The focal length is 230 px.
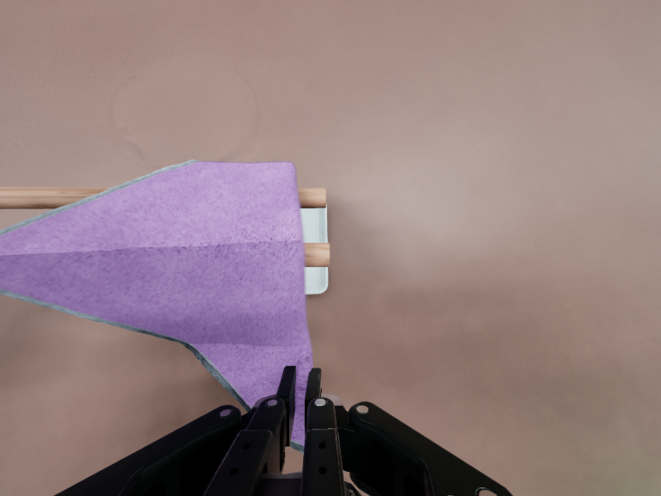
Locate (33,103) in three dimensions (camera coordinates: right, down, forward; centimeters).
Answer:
(-33.9, -16.4, 26.3)

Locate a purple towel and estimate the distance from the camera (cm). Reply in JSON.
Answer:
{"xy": [233, 220], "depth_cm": 12.0}

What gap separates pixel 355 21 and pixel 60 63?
0.348m

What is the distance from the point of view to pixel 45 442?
24.6 centimetres

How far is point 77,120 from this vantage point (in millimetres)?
264

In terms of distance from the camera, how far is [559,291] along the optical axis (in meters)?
0.271

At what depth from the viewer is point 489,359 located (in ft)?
0.867

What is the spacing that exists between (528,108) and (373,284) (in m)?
0.287

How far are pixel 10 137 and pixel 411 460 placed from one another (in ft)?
1.546

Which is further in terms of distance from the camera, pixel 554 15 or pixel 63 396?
pixel 554 15

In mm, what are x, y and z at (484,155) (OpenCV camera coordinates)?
(185, -111, 277)

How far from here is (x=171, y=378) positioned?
0.827 feet

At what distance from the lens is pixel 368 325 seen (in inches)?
10.27

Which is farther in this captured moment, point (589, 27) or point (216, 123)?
point (589, 27)

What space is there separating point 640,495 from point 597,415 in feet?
0.327

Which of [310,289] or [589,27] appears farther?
[589,27]

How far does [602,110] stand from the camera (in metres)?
0.285

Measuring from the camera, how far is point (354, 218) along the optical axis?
0.267 m
